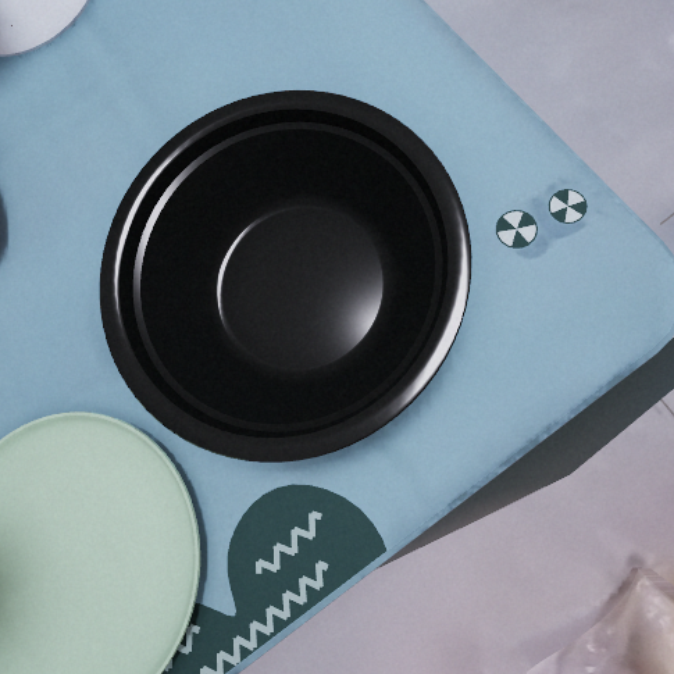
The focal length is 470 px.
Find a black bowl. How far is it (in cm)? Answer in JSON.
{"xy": [235, 332], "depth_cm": 23.9}
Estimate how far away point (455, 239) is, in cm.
18.7
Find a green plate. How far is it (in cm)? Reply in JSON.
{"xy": [49, 607], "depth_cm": 22.7}
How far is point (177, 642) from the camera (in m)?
0.207
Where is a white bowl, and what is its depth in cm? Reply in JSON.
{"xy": [20, 6], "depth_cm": 28.2}
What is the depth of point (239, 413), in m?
0.200
